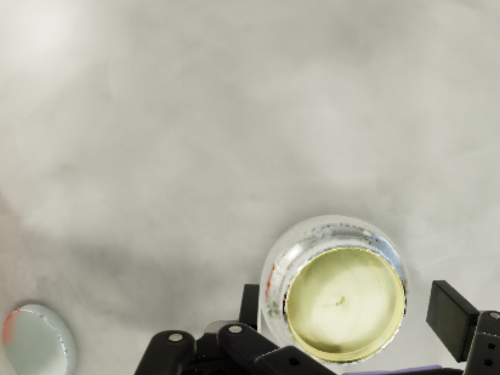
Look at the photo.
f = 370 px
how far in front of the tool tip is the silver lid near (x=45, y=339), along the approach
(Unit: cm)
About 3.1 cm, forward only.
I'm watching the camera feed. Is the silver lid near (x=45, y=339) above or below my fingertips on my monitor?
In the camera image, the silver lid near (x=45, y=339) is below the fingertips.
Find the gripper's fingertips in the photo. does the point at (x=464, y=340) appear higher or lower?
In the photo, the point at (x=464, y=340) appears lower than the gripper's fingertips.
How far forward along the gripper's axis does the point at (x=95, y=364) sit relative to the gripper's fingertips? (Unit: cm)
About 4.1 cm.
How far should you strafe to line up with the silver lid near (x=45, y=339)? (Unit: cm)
About 19.4 cm to the left, I think.
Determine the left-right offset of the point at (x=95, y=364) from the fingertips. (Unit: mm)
163 mm to the left, roughly.
